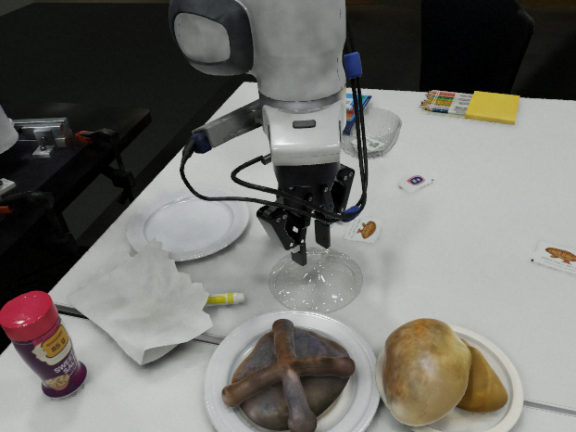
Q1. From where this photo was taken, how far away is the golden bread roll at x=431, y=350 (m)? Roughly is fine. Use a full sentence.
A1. From where the picture was taken, the golden bread roll at x=431, y=350 is about 0.47 m away.

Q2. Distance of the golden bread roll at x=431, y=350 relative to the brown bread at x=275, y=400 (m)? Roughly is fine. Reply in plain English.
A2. Straight-line distance, the brown bread at x=275, y=400 to the golden bread roll at x=431, y=350: 0.16 m.

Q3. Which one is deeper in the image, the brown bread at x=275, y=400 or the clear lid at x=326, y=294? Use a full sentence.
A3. Between the clear lid at x=326, y=294 and the brown bread at x=275, y=400, the greater distance from the camera belongs to the clear lid.

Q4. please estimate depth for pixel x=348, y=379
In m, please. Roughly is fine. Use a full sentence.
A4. Measured from the camera, pixel x=348, y=379 is 0.53 m away.

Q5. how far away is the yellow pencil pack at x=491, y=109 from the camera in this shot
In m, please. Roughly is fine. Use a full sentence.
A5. From the viewpoint of this photo, the yellow pencil pack at x=491, y=109 is 1.00 m away.

